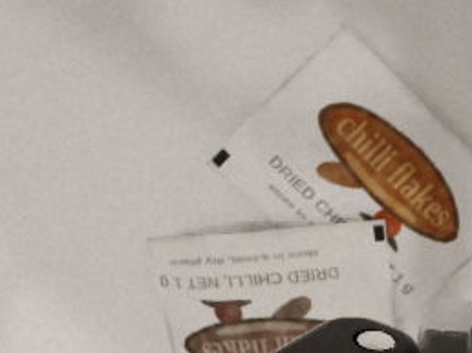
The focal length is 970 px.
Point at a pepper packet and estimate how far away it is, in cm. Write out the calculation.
Position in the image: (339, 172)
Edge pixels: (273, 91), (455, 273)
Size in the image = sqrt((455 - 273)^2 + (273 - 91)^2) = 257 px
Physical size ≈ 6.3 cm
Distance from the camera = focal length * physical size / size in the image = 970 * 6.3 / 257 = 23.8 cm
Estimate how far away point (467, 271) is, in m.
0.241
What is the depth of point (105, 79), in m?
0.225
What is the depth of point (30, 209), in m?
0.234
